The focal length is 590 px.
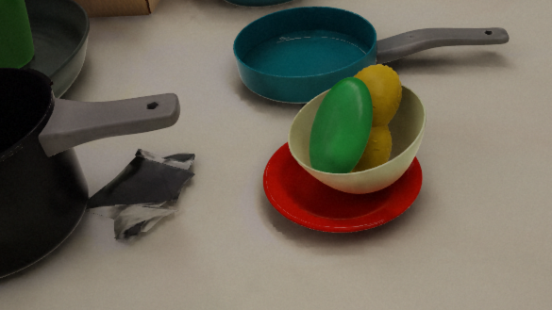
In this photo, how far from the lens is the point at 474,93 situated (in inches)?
16.83

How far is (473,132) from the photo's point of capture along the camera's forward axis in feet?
1.292

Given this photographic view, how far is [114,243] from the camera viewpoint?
35.6cm

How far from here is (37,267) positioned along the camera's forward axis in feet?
1.145

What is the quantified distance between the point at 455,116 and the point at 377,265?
0.144m

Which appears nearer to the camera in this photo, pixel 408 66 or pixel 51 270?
pixel 51 270

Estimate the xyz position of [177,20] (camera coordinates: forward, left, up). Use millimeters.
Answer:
(583, 96, 132)

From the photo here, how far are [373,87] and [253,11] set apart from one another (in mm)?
268

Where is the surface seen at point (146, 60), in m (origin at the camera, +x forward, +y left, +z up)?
(0.527, 0.115, 0.084)

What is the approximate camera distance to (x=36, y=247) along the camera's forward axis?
34.0 centimetres

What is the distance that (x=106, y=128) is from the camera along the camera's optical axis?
1.064ft

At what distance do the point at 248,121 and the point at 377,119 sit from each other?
0.403ft

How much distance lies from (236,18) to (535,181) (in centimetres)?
32.7

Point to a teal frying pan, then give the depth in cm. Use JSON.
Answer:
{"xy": [322, 38], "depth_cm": 51.5}

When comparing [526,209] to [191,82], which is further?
[191,82]

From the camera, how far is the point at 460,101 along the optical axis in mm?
422

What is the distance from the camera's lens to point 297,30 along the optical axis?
521mm
